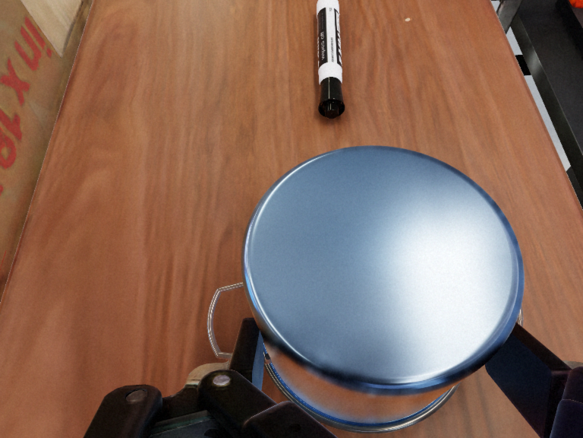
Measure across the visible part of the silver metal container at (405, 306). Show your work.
Real size ~ 8.5 cm
Edges: (253, 210), (489, 359)
Apparent size = sqrt((489 - 253)**2 + (359 - 210)**2) = 279 px
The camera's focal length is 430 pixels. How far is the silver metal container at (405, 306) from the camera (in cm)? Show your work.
Depth = focal length * real size / apparent size = 430 * 8.5 / 279 = 13.1 cm
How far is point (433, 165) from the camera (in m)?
0.154
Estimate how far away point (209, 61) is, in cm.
33.4
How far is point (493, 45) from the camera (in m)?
0.335
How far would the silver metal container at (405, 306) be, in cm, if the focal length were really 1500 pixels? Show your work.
Depth = focal length * real size / apparent size = 1500 * 8.5 / 279 = 45.7 cm
